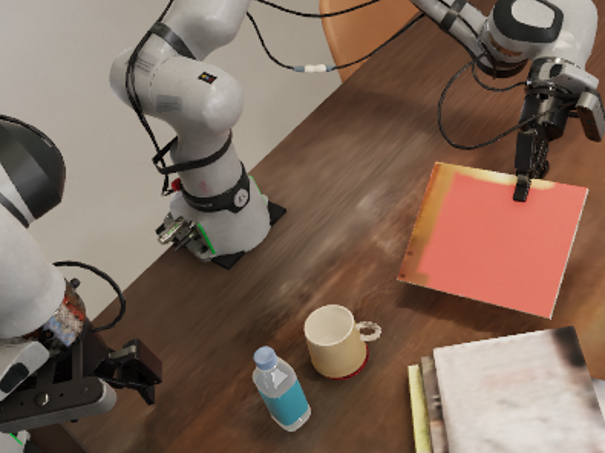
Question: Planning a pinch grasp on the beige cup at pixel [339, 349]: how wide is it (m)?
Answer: about 0.11 metres

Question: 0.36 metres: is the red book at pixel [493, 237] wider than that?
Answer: no

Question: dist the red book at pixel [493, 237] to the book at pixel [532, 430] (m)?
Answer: about 0.32 metres

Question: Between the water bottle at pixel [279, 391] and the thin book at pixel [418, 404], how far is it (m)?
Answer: about 0.21 metres

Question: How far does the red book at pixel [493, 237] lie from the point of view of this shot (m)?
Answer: about 1.29 metres

